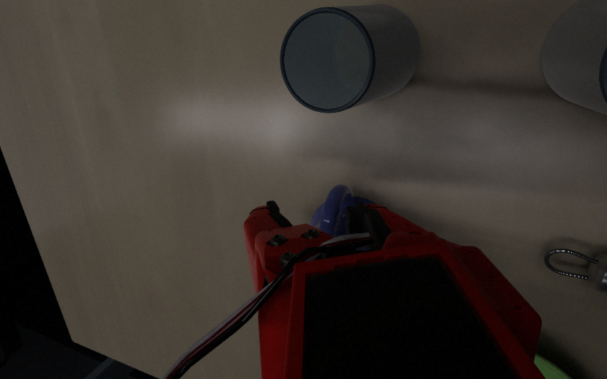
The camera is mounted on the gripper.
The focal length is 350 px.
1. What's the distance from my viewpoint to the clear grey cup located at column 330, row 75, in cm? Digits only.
12.2
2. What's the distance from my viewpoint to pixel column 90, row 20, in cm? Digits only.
25.1
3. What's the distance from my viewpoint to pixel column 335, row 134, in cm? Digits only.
20.4
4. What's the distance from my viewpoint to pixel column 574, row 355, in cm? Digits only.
19.3
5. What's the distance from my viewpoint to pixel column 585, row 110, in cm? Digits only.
14.9
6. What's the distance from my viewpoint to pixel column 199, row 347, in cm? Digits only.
7.5
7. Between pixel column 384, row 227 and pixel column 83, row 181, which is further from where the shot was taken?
pixel column 83, row 181
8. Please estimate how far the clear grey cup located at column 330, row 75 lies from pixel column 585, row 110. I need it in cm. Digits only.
11.6
